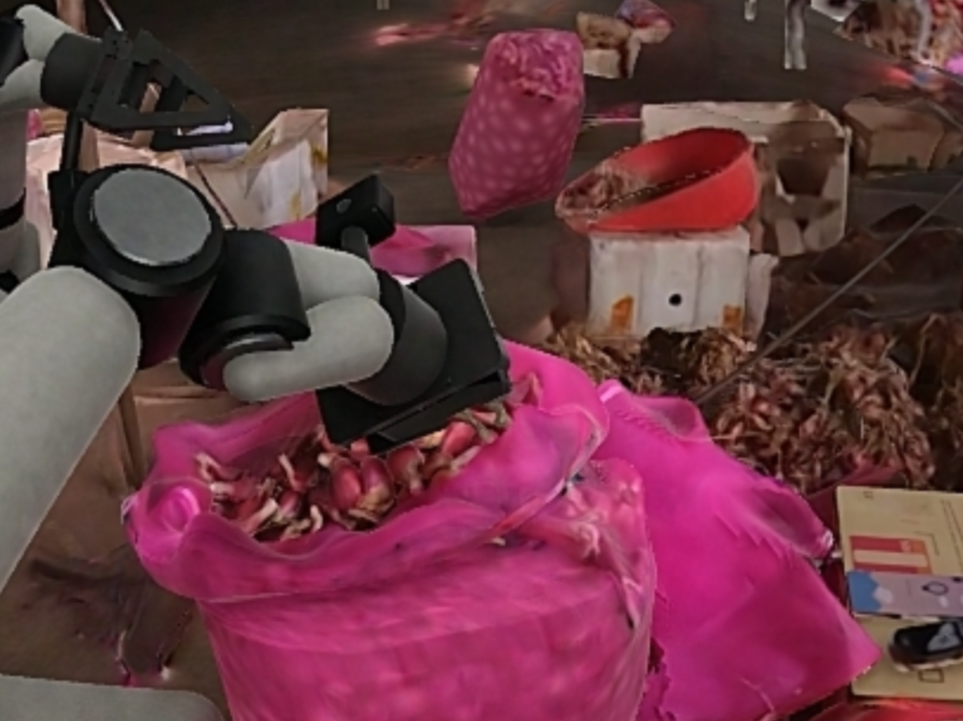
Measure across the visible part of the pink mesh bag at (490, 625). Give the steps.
Real size: about 32.0 cm
Opposite edges: (225, 692), (656, 584)
Apparent size = sqrt((656 - 225)^2 + (692 - 584)^2) = 444 px
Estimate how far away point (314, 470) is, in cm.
68.1
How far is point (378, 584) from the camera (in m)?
0.57
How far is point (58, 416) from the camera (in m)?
0.26
